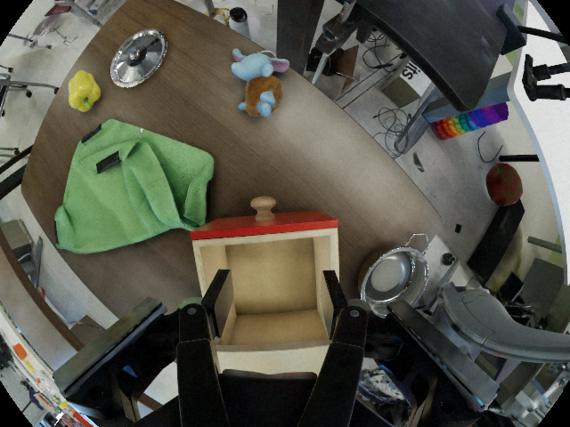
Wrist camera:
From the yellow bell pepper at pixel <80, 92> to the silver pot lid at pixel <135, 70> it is 83 mm.
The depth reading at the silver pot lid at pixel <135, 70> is 218 mm.
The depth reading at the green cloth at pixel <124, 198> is 242 mm.
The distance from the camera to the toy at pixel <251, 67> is 199 mm.
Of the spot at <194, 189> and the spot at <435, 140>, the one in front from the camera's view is the spot at <194, 189>.
